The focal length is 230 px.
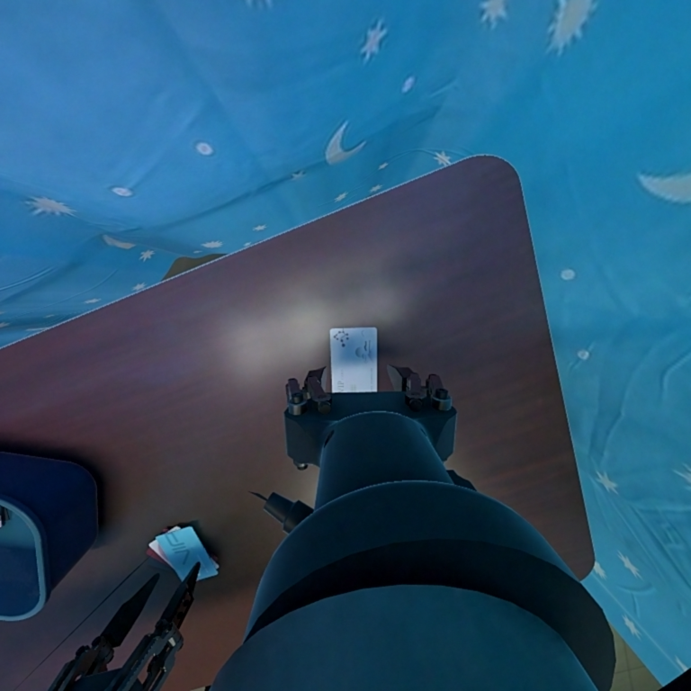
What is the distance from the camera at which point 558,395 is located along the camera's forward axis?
0.281m

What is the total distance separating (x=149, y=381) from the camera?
10.84 inches

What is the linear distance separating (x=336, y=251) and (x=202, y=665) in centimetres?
66.9

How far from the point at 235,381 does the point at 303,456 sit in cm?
19.9

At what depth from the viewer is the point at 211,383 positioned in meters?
0.276

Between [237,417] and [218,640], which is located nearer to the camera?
[237,417]

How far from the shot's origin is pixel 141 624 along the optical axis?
350 millimetres

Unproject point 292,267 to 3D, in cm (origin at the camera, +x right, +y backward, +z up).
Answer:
(-5.8, -25.1, 8.6)

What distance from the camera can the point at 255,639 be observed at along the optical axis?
0.031 meters

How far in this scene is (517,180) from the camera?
0.235 m

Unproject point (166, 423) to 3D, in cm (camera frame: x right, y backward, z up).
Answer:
(-22.6, -28.6, -9.8)

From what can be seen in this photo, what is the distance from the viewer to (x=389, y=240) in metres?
0.246

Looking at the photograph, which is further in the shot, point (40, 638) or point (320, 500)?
point (40, 638)

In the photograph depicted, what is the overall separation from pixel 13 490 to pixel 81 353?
0.483 ft

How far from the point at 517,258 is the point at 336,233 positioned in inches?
7.93

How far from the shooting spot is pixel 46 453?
0.293 m

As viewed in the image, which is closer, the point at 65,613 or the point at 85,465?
the point at 85,465
